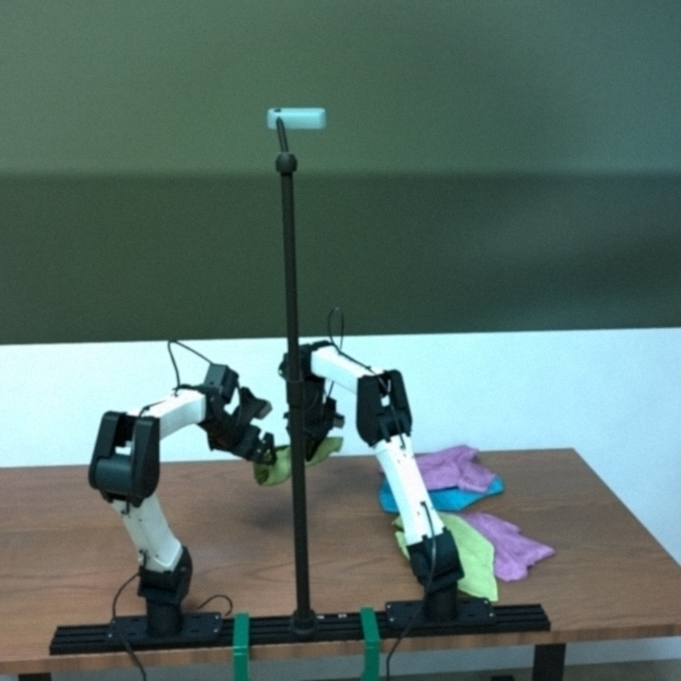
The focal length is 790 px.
> distance camera the spot at (163, 253)
Reply in plain English.
The spot at (163, 253) appears at a camera distance of 2.01m.
> I'd like the distance from the camera to the purple cloth near (451, 462). Reply in plain English.
From the viewpoint of this photo, the purple cloth near (451, 462) is 2.07m away.
> Estimate the camera's range to the spot at (498, 501). Reply in plain English.
The spot at (498, 501) has a depth from the camera of 1.96m.
> how far is the spot at (498, 501) from the purple cloth near (451, 462) in real life
Reply in plain English.
The purple cloth near (451, 462) and the spot at (498, 501) are 0.17m apart.
> Next, the distance between the spot at (223, 343) and the spot at (503, 271). Reply in plain English.
The spot at (223, 343) and the spot at (503, 271) sit about 0.77m from each other.
